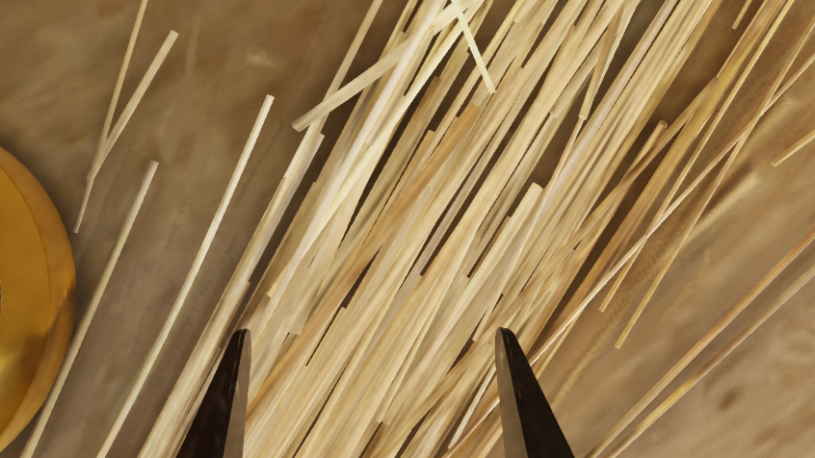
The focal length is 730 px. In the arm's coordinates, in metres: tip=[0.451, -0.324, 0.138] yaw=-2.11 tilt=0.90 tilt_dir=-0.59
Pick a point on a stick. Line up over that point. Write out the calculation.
Stick: pixel (494, 78)
Where the gripper would land: (350, 292)
Gap right in the picture ~ 0.039 m
Gap up in the picture ~ 0.058 m
Picture right, in the arm's axes = (cos(yaw), sin(yaw)) = (cos(-2.11), sin(-2.11)) = (-0.513, -0.858)
Picture up, in the arm's axes = (-sin(yaw), cos(yaw)) = (0.858, -0.513)
Move = gap right * picture right + gap up * picture up = 0.039 * (-0.513, -0.858) + 0.058 * (0.858, -0.513) = (0.030, -0.063) m
New position = tip + move = (0.451, -0.324) + (0.030, -0.063) = (0.481, -0.387) m
Length of the move = sqrt(0.030**2 + (-0.063)**2) = 0.070 m
Lined up to begin with (within 0.02 m)? 0.070 >= 0.02, so no
